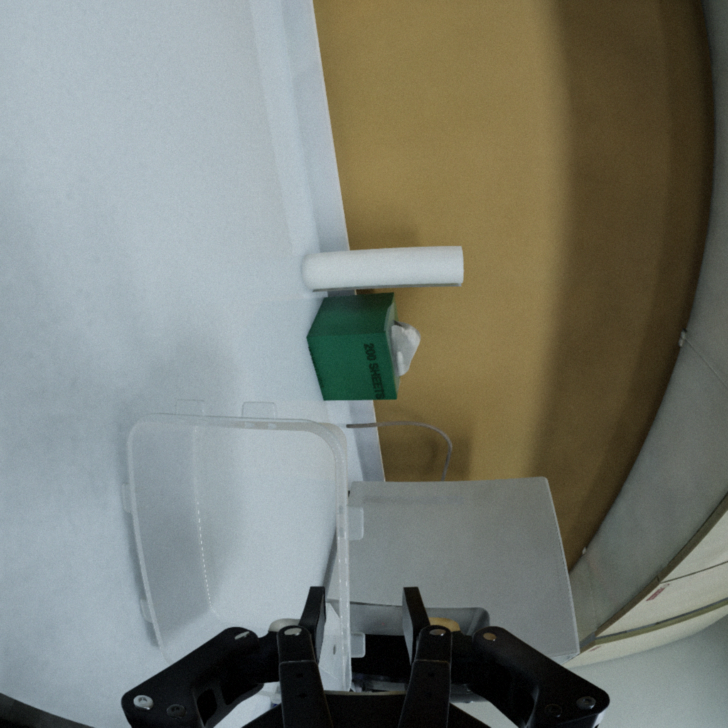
how far away is the thin grey-brown rod at x=360, y=426 from the camera in this shot
Roughly is fine.
The camera is 69 centimeters from the thin grey-brown rod at x=360, y=426.
How much distance separates the camera from the green tissue box at x=338, y=345? Roughly is fine.
Looks like 50 centimeters.
the point at x=119, y=72 further from lens than the cabinet door at x=716, y=578
True or false?
false
Under 20 centimeters from the camera, the white roll at x=428, y=264? True or false?
false
